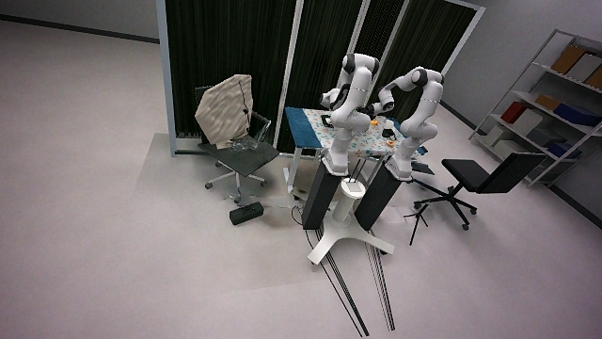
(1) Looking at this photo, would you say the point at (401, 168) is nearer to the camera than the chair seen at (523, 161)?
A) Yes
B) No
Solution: A
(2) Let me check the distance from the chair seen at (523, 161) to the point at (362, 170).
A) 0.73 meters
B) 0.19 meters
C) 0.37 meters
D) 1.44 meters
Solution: D
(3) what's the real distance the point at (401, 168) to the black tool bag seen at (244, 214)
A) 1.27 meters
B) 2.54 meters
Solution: A
